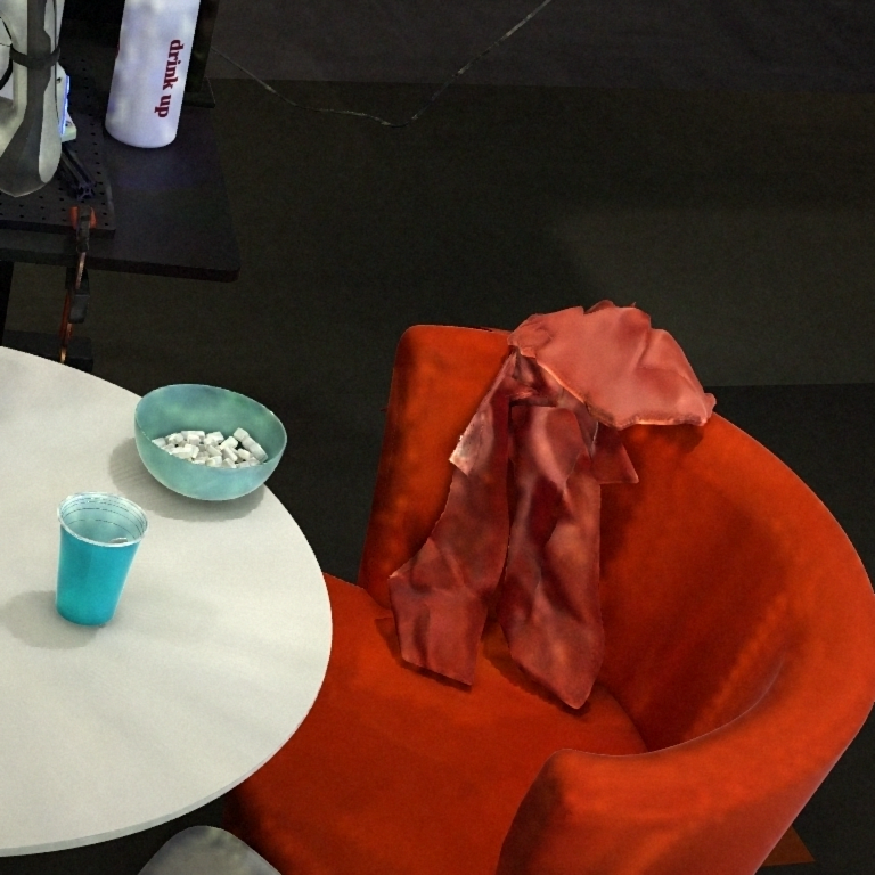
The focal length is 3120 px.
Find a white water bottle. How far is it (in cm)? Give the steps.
Location: (161, 32)
Edges: (115, 64), (186, 76)
Size in the image = √((186 - 115)² + (76 - 64)²) = 72 px
Actual size ≈ 9.1 cm
Distance = focal length × actual size / size in the image = 3120 × 9.1 / 72 = 394.3 cm
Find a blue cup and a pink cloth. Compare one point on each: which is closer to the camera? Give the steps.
Blue cup: pixel (90, 602), depth ≈ 321.9 cm
Pink cloth: pixel (572, 438), depth ≈ 378.5 cm
Comparison: 321.9 < 378.5
Closer to the camera: blue cup
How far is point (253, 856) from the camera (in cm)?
319.8
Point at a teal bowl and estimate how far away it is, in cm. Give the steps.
Location: (226, 413)
Edges: (135, 442), (286, 442)
Size in the image = 286 - 135 = 151 px
Actual size ≈ 17.3 cm
Distance = focal length × actual size / size in the image = 3120 × 17.3 / 151 = 357.5 cm
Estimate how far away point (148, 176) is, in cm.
390.7
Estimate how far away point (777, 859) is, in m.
4.39
